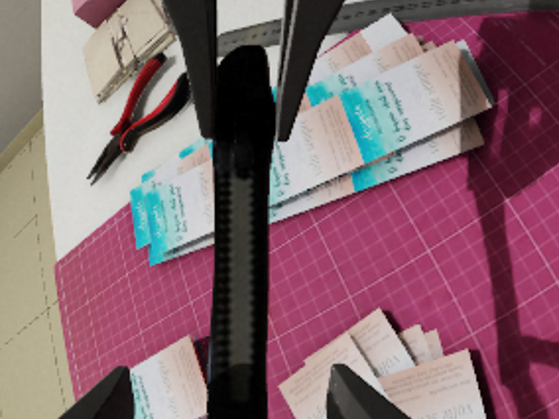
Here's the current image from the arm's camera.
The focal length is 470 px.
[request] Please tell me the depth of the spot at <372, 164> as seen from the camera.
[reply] about 264 mm
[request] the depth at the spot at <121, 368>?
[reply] about 97 mm
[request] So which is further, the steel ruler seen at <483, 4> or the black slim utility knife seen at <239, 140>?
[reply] the steel ruler
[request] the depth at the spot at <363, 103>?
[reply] about 274 mm
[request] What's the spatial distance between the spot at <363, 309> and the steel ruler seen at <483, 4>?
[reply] about 205 mm
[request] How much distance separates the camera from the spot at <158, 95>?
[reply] about 401 mm
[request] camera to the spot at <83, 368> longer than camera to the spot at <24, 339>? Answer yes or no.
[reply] no
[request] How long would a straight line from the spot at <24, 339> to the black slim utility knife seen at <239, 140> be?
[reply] about 1874 mm
